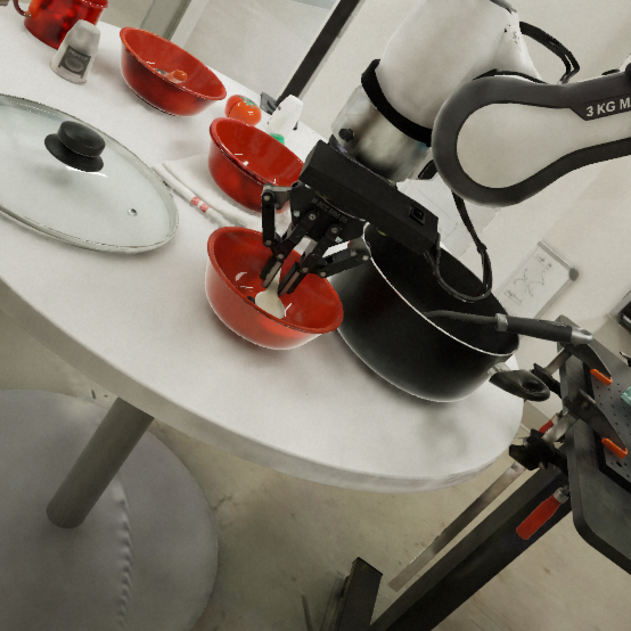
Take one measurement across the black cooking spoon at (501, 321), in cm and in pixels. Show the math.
Actual size ≈ 21.1 cm
Opposite edges: (431, 310), (593, 337)
Size in pixels = sqrt((593 - 431)^2 + (337 - 310)^2) = 164 px
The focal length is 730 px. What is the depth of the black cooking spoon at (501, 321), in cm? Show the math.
Distance = focal length * actual size / size in pixels = 730 * 21.1 / 164 = 93.9 cm
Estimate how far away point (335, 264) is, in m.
0.747
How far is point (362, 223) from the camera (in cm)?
72.6
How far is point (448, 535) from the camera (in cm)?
103.1
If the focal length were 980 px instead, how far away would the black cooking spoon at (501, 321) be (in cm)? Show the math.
Distance = focal length * actual size / size in pixels = 980 * 21.1 / 164 = 126.1 cm
